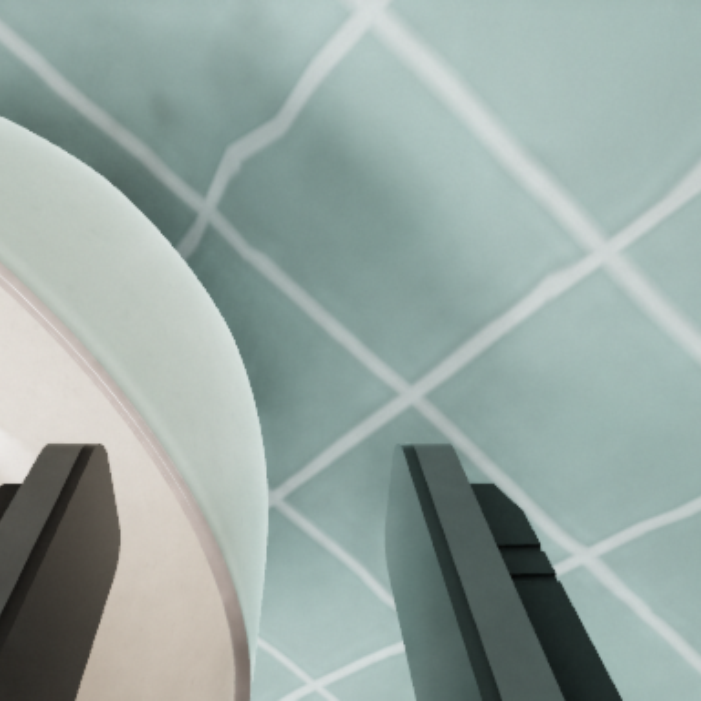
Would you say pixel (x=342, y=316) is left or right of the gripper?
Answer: right
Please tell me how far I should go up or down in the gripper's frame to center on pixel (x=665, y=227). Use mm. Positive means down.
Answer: -33
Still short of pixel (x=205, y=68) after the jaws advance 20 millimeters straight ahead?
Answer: Yep
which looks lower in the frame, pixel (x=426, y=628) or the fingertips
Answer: Pixel (x=426, y=628)
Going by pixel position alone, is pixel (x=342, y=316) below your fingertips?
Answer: Nope
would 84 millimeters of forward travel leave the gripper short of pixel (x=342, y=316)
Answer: Nope
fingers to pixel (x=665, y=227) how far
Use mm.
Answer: 71
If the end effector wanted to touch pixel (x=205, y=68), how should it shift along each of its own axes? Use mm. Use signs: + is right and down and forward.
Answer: [-7, -52, 40]
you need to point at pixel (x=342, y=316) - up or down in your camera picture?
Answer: up
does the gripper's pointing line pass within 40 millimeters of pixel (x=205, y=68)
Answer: Nope
